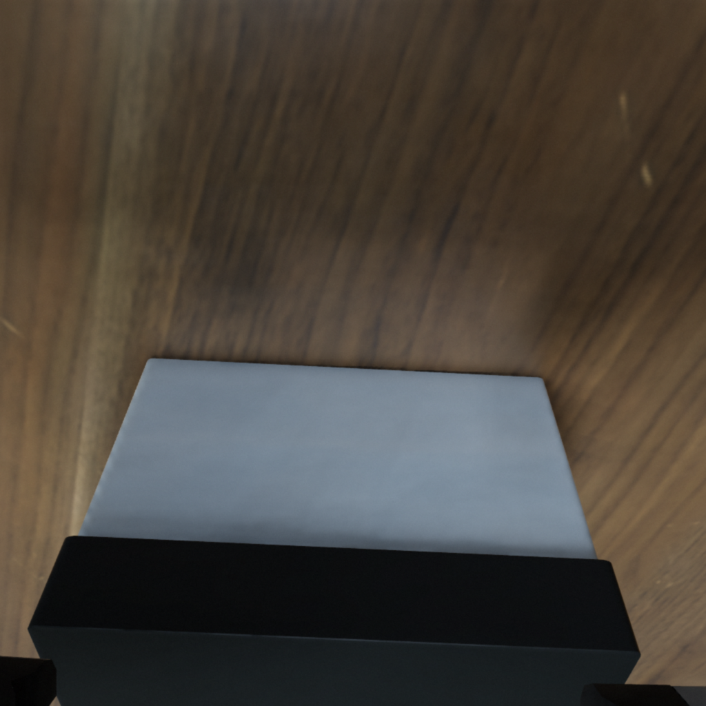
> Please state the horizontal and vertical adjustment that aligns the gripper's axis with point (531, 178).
Move 46 mm to the right and 81 mm up.
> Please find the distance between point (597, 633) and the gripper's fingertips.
67 mm.
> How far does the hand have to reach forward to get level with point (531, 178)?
76 mm ahead.
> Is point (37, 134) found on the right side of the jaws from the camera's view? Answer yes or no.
No.
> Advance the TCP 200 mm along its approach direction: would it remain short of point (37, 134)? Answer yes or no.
No.
